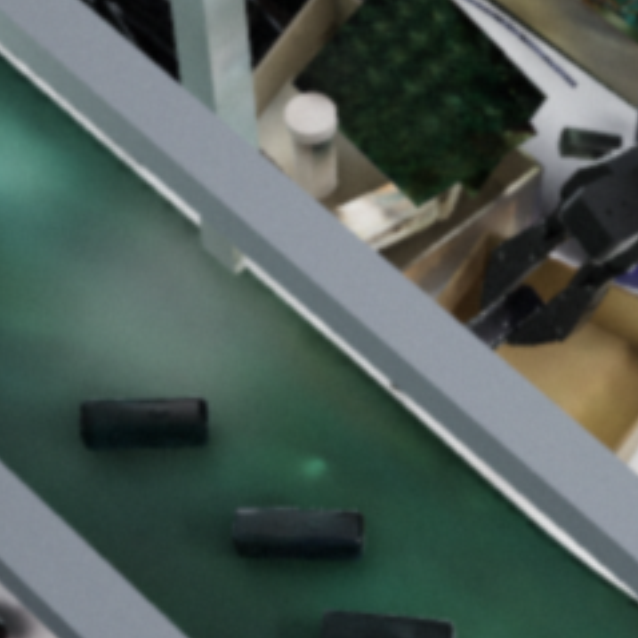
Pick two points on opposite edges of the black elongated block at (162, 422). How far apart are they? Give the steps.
True size ≈ 9.8 cm
Edge pixels: (80, 425), (210, 421)
Size in pixels = √((210 - 80)² + (425 - 421)²) = 130 px
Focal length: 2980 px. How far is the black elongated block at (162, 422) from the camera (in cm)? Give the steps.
Depth = focal length · true size / size in pixels = 2980 · 9.8 / 130 = 224.6 cm
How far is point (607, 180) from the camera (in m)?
2.085
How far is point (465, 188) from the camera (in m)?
2.321
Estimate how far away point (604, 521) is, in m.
1.241
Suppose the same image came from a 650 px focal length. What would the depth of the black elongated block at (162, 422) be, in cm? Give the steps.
Depth = focal length · true size / size in pixels = 650 · 9.8 / 130 = 49.0 cm
